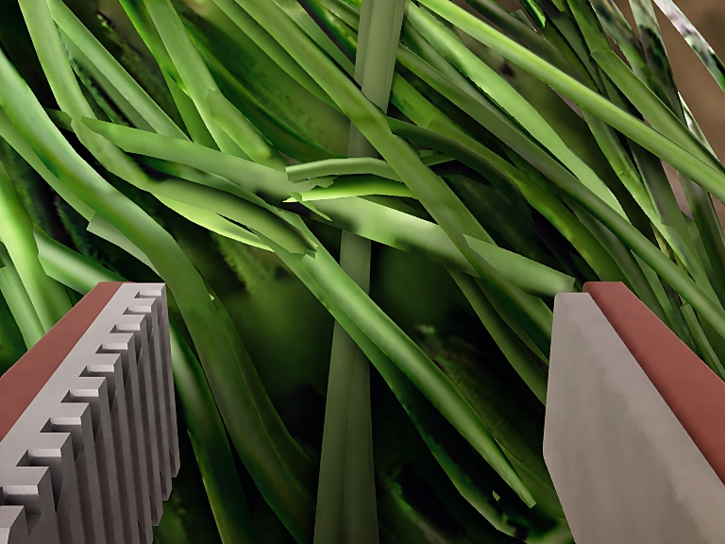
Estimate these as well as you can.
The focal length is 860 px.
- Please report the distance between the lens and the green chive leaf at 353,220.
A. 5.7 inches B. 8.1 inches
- A.
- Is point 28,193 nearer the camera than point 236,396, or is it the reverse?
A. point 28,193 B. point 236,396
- B.
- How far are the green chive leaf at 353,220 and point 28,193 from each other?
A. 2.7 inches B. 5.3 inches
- A.
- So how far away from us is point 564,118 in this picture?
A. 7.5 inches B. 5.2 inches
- A.
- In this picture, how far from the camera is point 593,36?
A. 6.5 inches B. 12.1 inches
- A.
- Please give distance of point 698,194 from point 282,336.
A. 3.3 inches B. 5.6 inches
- A.
